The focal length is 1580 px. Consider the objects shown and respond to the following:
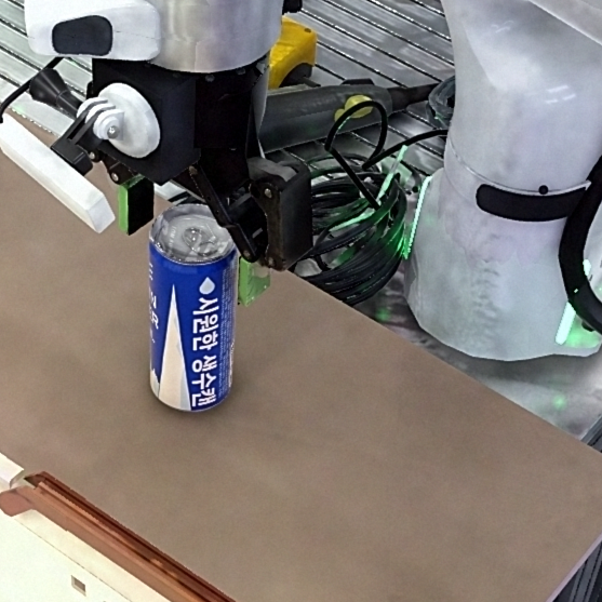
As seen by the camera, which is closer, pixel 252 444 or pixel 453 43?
pixel 252 444

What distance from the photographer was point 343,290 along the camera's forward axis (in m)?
1.217

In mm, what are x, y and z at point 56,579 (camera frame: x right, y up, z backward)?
(-113, -129, -732)

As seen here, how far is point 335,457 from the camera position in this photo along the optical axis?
3.241 feet

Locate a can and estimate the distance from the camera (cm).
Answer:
[192, 307], 93.7 cm

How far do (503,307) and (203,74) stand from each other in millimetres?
421

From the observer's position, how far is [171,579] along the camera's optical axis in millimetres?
665

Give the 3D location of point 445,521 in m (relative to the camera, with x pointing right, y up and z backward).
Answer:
(0.088, -0.134, -0.958)

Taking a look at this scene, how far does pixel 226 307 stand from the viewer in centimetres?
95.2

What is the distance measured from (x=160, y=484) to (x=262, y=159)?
22.4cm

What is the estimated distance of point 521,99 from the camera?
1045mm

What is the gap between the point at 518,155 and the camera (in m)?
1.071

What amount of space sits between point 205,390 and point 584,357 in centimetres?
36.2

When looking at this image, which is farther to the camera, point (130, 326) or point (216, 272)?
point (130, 326)

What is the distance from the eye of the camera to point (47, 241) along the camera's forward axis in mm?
1111

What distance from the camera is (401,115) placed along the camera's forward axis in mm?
1432

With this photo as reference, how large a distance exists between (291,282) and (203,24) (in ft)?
1.131

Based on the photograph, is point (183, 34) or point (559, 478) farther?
point (559, 478)
